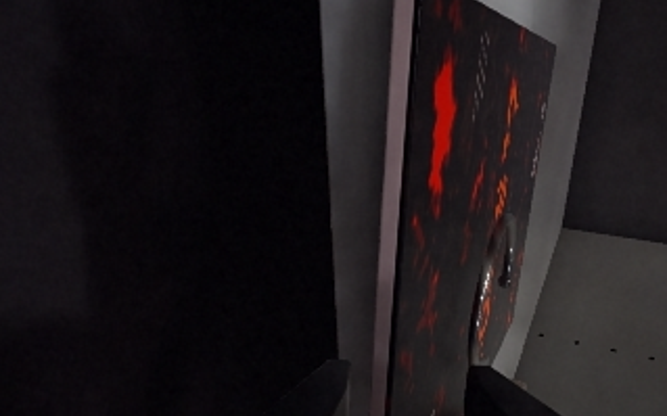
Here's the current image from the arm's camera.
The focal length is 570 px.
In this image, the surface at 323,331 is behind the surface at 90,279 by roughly 6.9 inches.
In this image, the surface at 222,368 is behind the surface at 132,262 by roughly 2.5 inches.
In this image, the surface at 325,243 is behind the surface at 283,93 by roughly 2.1 inches.
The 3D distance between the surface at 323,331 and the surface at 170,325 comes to 6.0 inches.
